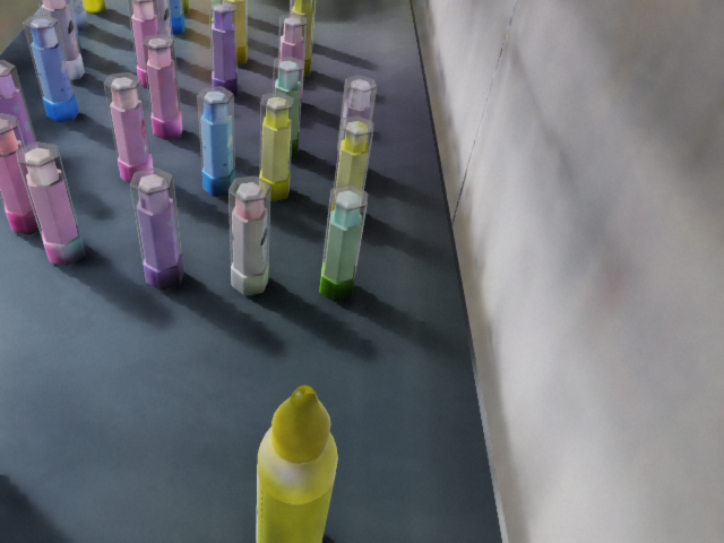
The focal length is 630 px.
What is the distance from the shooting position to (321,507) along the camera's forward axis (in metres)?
0.236

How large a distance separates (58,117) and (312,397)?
0.394 metres

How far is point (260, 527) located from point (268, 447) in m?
0.054

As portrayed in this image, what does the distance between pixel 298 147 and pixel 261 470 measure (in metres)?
0.316

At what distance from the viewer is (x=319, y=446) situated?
0.209 metres

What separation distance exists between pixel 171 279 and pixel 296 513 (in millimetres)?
196

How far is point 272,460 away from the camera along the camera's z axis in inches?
8.54

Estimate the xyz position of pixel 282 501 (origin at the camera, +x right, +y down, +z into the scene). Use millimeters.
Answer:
(-28, 82, 224)

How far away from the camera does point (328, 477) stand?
0.730 feet

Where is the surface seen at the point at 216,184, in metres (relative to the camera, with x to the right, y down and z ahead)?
(-0.102, -0.061, 0.443)

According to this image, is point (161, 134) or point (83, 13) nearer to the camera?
point (161, 134)

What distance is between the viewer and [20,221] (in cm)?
39.4

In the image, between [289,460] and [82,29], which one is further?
[82,29]

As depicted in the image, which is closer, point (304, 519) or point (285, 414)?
point (285, 414)

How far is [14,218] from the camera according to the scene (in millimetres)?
393

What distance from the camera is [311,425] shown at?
20.3 centimetres

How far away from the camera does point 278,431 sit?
0.677ft

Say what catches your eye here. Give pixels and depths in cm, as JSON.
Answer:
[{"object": "blue glue stick", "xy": [216, 127], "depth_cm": 41.1}, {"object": "purple glue stick", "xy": [146, 197], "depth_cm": 33.2}, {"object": "yellow glue bottle", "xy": [302, 457], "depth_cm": 21.0}, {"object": "pink glue stick", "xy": [69, 246], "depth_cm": 38.0}, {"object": "white glue stick", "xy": [251, 194], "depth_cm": 34.0}, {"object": "yellow glue stick", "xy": [270, 135], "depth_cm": 41.6}]
